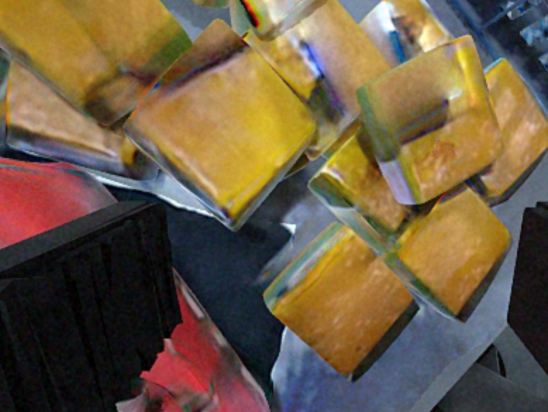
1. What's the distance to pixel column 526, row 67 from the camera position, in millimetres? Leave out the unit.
277
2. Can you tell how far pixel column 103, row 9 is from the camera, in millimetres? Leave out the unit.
185
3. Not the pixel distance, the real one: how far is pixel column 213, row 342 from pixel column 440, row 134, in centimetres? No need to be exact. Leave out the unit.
19
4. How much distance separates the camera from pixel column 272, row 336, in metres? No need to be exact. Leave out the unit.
0.26
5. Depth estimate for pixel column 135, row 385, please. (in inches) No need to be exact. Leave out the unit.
7
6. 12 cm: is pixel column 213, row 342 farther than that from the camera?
yep
